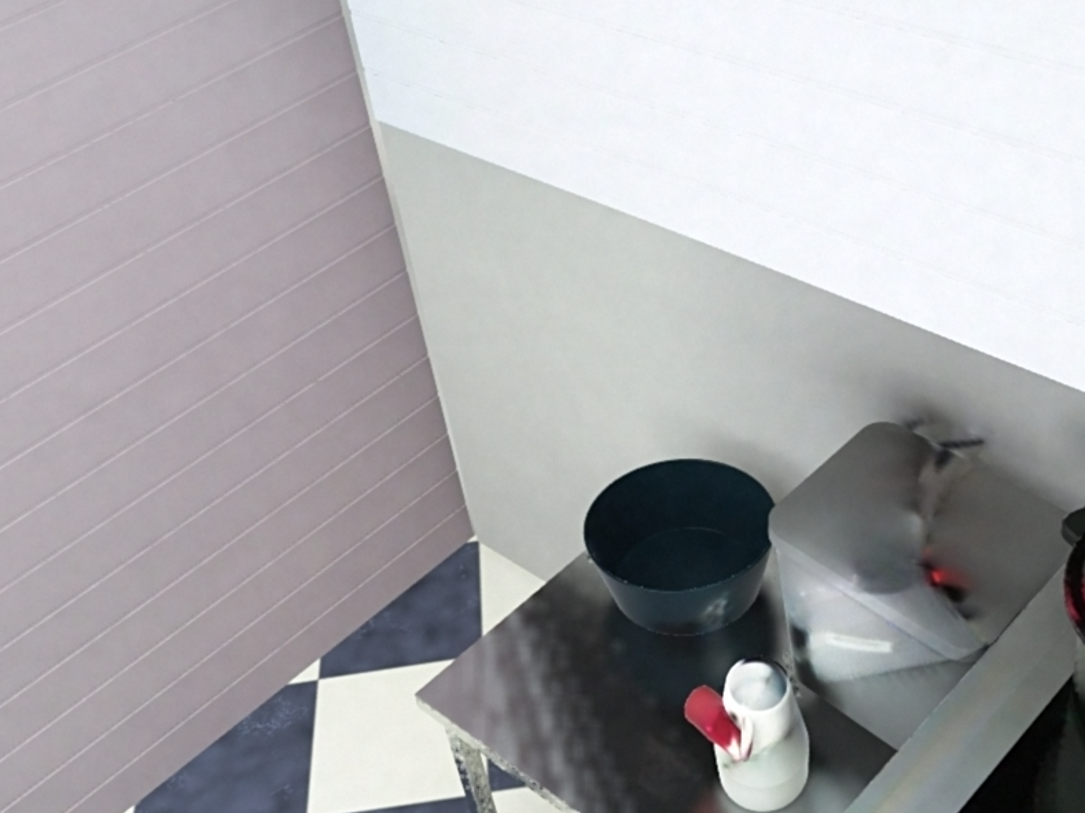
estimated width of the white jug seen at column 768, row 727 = 0.12 m.
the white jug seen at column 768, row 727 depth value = 1.70 m.
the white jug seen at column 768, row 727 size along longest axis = 0.18 m.
